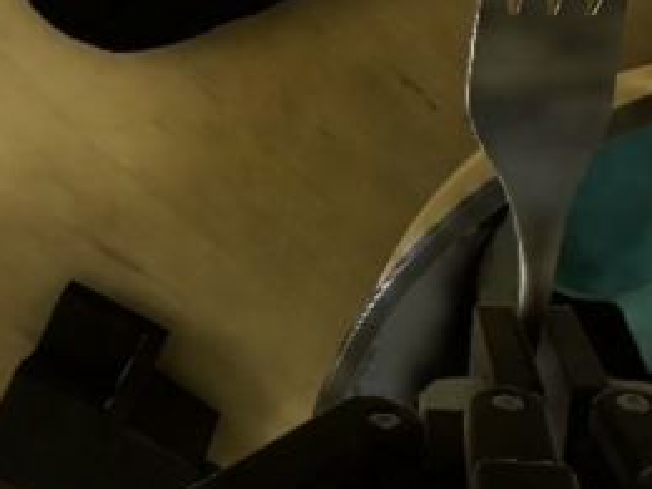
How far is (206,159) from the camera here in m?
0.350

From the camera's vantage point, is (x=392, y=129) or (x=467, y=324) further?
(x=467, y=324)

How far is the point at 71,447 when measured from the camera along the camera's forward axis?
35.7cm

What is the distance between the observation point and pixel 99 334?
0.372m

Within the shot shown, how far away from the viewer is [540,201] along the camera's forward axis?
0.155 meters

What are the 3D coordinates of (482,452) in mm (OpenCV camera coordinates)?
(20, 27, 109)

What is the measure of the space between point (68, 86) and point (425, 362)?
0.572 ft

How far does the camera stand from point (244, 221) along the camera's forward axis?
14.18 inches

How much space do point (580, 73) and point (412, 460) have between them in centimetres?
7.9

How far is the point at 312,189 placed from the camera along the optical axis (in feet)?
1.157

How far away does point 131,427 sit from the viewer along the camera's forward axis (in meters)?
0.351

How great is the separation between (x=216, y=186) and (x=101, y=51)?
0.211ft

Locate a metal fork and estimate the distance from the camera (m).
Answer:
[540,86], 0.157 m

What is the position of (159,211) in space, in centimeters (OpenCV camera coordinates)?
(-6.7, -1.2, 36.0)

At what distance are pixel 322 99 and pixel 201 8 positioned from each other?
54 millimetres

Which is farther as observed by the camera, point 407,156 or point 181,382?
point 181,382

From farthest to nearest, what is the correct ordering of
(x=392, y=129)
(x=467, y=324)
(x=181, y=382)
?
(x=181, y=382)
(x=467, y=324)
(x=392, y=129)

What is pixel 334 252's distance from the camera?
364 mm
